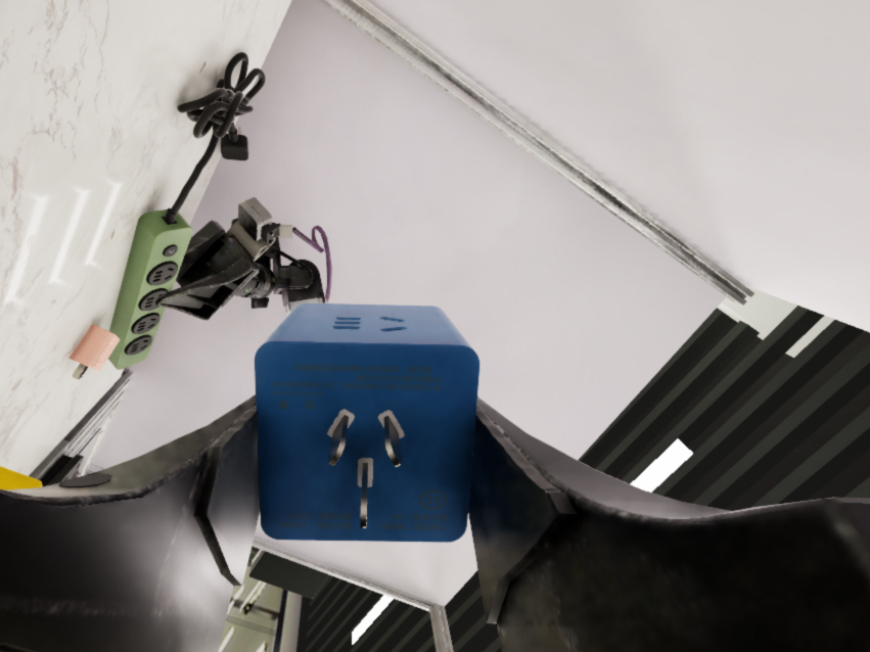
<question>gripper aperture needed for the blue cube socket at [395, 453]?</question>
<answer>Probably around 5.9 cm.</answer>
